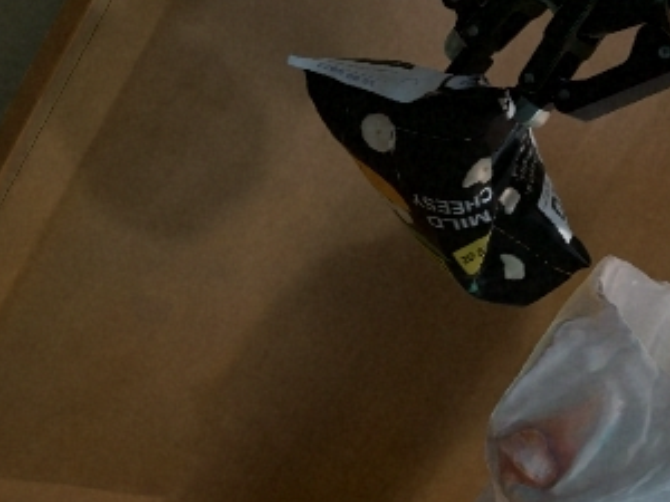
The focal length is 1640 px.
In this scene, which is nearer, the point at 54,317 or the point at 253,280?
the point at 54,317

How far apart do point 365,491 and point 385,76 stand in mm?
515

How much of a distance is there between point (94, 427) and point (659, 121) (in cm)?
44.1

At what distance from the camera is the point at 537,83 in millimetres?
727

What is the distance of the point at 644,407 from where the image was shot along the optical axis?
887mm

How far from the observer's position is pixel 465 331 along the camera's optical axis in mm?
1145

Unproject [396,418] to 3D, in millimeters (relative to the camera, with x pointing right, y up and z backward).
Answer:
(43, -118, -1158)

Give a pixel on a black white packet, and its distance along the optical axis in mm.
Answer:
(465, 199), 737 mm

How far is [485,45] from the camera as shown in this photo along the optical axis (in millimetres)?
752

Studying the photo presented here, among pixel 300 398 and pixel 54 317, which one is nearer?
pixel 54 317

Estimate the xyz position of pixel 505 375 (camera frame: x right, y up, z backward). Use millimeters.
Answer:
(124, -91, -1204)

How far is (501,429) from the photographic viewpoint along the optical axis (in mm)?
916

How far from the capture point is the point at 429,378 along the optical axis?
115.3 cm

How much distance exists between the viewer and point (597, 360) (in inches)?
35.58

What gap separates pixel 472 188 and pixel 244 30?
0.20m

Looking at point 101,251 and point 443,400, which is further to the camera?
point 443,400

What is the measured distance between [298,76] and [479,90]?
23.9 centimetres

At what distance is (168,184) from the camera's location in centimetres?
91.1
